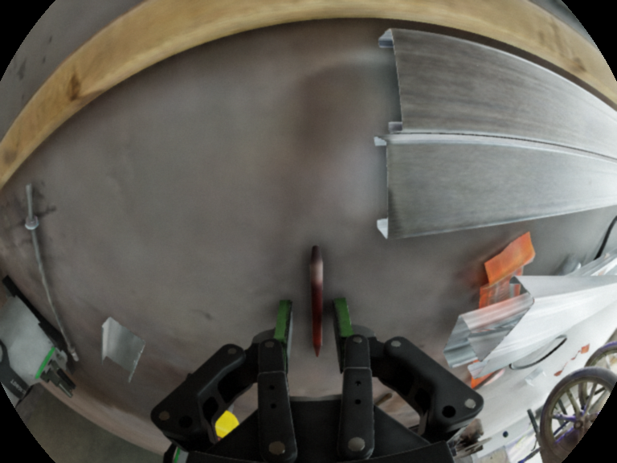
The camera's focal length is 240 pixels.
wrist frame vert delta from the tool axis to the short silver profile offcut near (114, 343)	down 3.3 inches
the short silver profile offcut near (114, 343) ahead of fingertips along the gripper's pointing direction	0.5 inches
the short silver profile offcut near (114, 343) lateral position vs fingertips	left 9.1 inches
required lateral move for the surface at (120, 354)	left
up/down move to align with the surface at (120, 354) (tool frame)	down 4.2 inches
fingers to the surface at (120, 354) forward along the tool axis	0.7 inches
